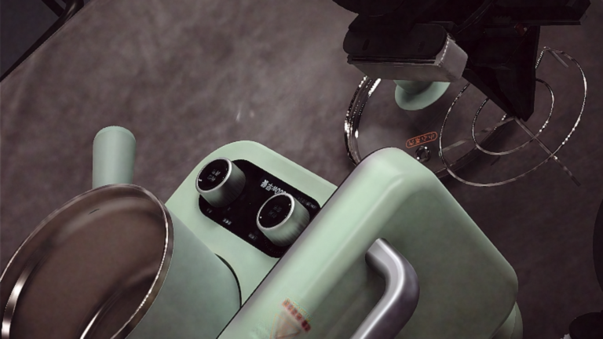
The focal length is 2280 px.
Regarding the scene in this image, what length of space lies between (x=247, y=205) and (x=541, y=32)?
24.8 cm

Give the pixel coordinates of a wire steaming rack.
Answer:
[537, 134]

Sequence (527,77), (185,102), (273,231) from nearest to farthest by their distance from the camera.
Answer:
(527,77), (273,231), (185,102)

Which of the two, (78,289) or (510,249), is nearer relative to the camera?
(510,249)

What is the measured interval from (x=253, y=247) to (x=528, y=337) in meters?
0.225

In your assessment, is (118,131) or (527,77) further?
(118,131)

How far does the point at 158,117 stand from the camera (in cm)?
187.3

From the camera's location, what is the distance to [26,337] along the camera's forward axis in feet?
5.310

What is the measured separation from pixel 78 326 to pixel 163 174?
201 mm

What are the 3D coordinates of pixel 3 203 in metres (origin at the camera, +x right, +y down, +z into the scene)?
(-0.252, 0.029, 1.929)

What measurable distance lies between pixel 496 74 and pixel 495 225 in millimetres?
149

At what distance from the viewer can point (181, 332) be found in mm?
1536

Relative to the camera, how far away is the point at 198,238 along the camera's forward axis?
5.236 ft

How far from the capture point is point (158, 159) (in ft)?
6.033

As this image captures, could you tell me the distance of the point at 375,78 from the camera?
4.645 ft

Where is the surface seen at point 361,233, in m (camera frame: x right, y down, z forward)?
(0.033, 0.036, 1.270)

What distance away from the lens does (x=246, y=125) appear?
179.9cm

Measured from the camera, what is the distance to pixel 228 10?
6.248ft
